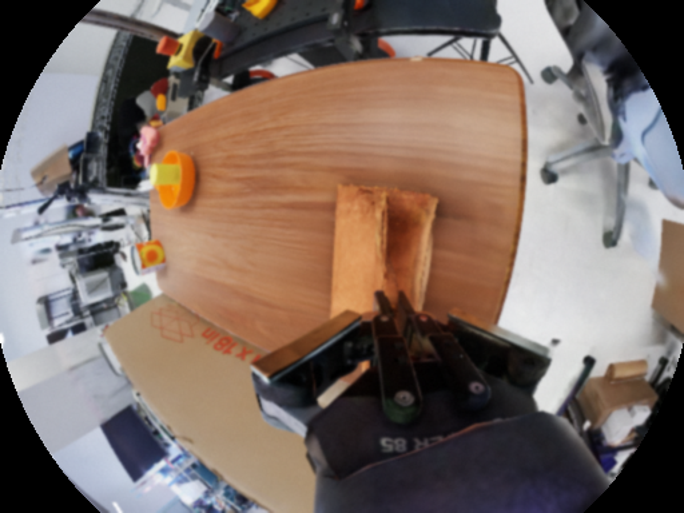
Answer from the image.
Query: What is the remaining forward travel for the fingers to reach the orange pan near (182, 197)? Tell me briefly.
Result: Approx. 5.7 inches.
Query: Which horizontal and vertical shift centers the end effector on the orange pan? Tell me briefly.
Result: Roughly 10.2 inches to the left and 3.2 inches up.
